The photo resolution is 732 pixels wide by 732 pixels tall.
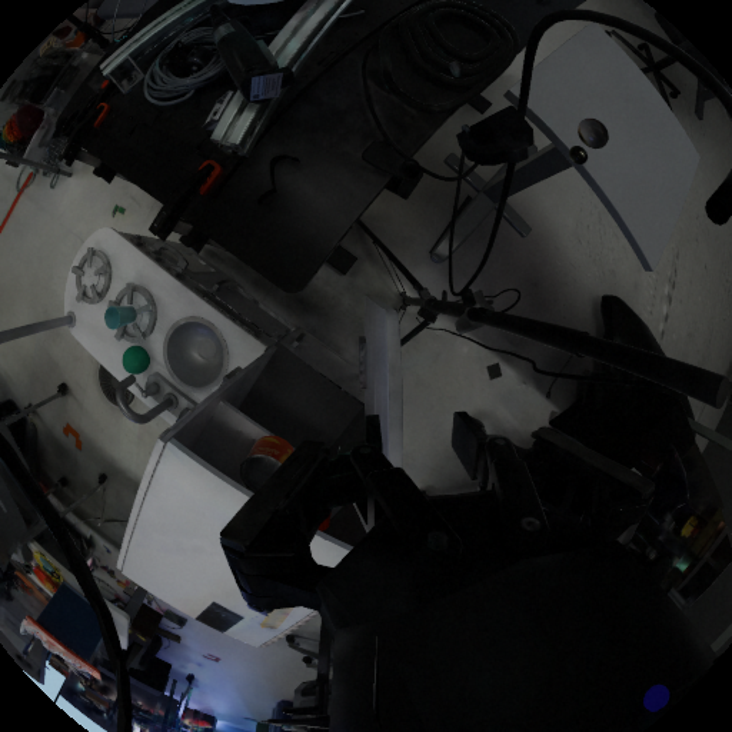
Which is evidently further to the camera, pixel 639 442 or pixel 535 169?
pixel 639 442

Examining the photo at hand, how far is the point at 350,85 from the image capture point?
27.8cm

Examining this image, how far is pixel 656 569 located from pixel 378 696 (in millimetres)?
1294

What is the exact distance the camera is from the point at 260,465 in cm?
38.2

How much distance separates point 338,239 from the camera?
0.33 m

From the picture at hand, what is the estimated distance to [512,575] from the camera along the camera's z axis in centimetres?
3.6

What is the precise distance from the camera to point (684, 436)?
77.3cm

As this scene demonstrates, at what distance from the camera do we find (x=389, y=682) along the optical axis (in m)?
0.03

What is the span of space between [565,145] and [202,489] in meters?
0.68

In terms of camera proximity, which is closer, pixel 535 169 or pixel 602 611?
pixel 602 611

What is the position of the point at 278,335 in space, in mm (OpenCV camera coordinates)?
(-211, -74, 736)

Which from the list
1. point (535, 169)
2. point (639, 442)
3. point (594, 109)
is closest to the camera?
point (594, 109)

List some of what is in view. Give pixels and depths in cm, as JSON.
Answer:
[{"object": "coiled grey cable", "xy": [186, 85], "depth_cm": 23.2}, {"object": "teal cup", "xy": [127, 316], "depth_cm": 52.6}, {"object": "flat panel", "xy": [388, 342], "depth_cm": 20.5}, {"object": "grey sink bowl", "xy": [199, 368], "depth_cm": 66.2}]

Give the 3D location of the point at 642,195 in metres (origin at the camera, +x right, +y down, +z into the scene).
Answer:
(0.517, -0.319, 0.367)

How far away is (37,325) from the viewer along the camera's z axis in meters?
0.44

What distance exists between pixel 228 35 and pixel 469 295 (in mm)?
398

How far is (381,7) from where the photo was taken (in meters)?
0.23

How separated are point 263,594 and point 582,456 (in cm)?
11.6
